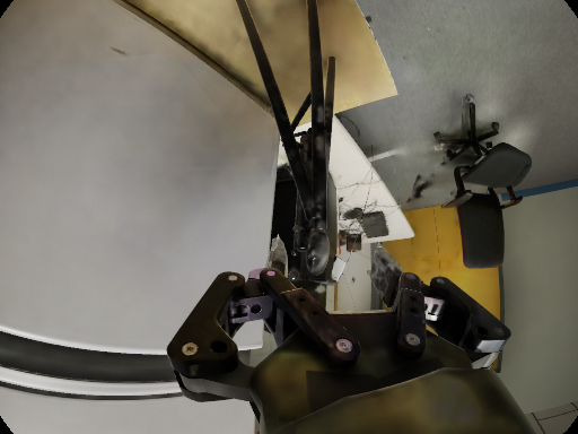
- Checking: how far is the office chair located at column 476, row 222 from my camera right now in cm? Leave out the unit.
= 120.9
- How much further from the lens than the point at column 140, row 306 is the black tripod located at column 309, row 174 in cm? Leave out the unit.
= 5.2
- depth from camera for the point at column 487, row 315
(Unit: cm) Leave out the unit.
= 8.0
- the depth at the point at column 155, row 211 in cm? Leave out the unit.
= 15.4
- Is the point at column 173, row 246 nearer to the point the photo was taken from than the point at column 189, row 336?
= No.
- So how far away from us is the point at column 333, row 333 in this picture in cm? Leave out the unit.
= 7.3
